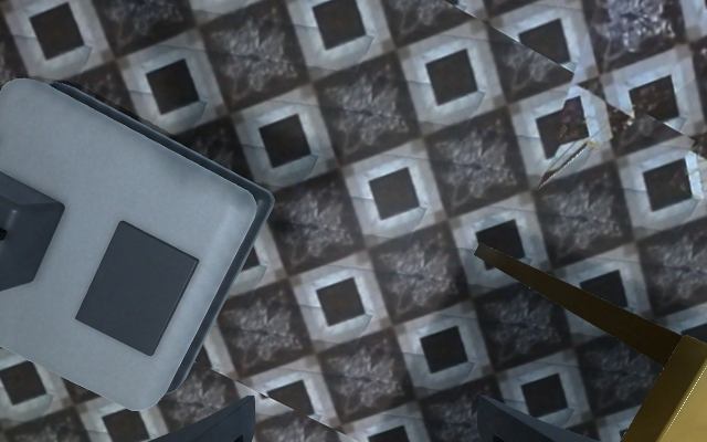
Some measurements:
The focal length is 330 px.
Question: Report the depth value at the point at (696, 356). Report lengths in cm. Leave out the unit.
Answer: 27.1

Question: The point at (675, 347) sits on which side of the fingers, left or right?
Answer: right

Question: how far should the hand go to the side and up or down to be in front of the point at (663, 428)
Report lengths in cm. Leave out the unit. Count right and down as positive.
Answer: [24.8, 10.7]

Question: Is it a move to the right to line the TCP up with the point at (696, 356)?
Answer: Yes.

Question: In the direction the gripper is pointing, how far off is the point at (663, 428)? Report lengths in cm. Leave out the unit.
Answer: 12.6

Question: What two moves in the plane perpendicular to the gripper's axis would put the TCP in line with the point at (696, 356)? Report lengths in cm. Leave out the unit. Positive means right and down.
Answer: [27.5, 4.9]

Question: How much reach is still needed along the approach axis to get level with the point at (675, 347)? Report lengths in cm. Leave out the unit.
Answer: 15.2

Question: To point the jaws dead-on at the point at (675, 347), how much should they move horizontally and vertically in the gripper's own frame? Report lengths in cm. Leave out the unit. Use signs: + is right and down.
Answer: [27.7, 5.1]

